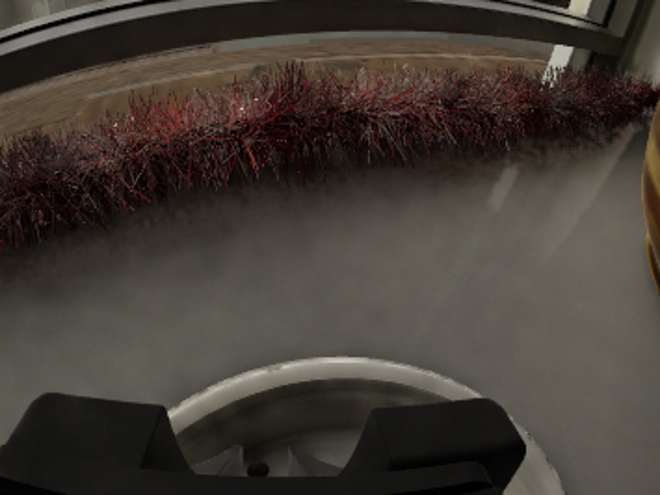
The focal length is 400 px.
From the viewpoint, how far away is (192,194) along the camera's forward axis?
0.25 metres

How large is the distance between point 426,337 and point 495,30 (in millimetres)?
516

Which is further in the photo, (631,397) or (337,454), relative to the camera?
(631,397)

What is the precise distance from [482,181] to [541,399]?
0.17 meters

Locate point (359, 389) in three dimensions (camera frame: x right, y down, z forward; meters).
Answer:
(0.014, 0.061, 0.167)

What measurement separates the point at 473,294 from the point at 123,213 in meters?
0.23

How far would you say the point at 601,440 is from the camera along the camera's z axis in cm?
17.7

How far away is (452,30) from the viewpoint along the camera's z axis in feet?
1.59

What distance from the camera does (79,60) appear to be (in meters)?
0.33

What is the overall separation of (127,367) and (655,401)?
0.32 m

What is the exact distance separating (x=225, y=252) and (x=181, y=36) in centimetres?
27.6

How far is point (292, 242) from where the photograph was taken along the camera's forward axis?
9.40 inches

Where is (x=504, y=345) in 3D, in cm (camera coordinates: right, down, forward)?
(10.1, 5.5, 21.2)

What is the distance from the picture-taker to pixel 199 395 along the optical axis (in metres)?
0.15

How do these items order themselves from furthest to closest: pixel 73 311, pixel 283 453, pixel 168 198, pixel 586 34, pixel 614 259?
pixel 586 34, pixel 614 259, pixel 168 198, pixel 73 311, pixel 283 453

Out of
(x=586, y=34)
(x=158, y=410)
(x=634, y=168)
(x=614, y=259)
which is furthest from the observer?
(x=586, y=34)

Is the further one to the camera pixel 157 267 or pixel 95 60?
pixel 95 60

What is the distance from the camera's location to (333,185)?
276 mm

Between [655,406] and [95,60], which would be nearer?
[655,406]

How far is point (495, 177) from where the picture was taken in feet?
1.01

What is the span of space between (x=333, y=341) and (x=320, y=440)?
2.05 inches

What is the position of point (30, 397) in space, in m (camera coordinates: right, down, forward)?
(-0.148, 0.077, 0.152)

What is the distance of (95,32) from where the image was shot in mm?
313
